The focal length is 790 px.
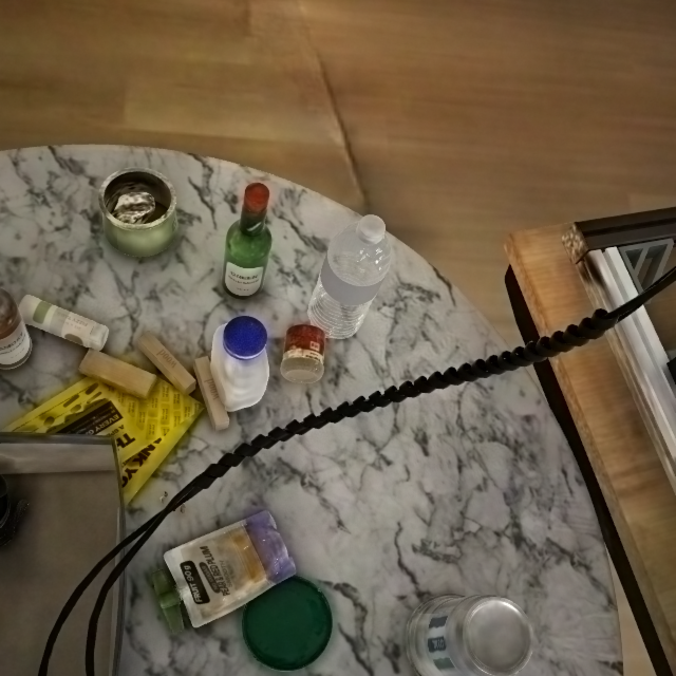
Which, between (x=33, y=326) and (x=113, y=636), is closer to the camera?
(x=113, y=636)

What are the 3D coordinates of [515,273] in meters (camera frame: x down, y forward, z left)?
(-0.078, 0.944, -0.214)

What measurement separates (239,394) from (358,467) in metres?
0.162

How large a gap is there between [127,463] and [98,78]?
1.384 meters

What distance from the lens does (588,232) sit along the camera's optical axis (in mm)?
926

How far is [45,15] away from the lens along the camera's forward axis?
194.2cm

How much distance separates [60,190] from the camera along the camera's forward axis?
907mm

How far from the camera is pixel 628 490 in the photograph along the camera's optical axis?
830 mm

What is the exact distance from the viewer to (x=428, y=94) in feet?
6.796

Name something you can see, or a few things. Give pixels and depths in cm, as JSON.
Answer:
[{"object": "small jar", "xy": [312, 346], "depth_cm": 83.7}, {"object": "white milk bottle", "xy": [237, 373], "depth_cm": 74.2}, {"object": "green container", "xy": [126, 210], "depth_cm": 85.5}, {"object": "small packet", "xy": [211, 593], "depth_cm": 74.2}, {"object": "green lid", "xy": [269, 622], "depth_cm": 75.6}, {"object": "clear water bottle", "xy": [354, 279], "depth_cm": 76.4}]

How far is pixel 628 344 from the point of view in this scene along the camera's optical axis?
2.844ft

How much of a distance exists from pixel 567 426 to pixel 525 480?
11.9 cm

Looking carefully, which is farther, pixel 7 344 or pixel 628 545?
pixel 628 545

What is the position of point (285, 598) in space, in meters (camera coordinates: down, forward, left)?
(0.254, 0.767, 0.051)

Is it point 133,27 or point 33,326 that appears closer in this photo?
point 33,326

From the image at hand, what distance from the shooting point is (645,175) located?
2.098 metres

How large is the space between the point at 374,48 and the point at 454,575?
164.7 cm

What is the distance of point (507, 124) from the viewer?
2.081 m
